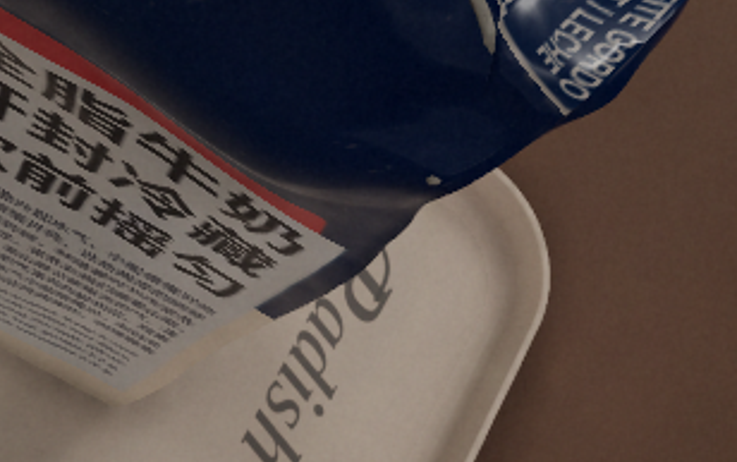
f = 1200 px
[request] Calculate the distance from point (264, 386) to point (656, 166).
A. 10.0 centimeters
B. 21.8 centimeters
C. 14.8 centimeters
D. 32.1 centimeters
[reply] C
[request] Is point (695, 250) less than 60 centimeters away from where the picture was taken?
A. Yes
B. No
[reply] A
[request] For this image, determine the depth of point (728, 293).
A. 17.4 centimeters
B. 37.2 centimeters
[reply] B
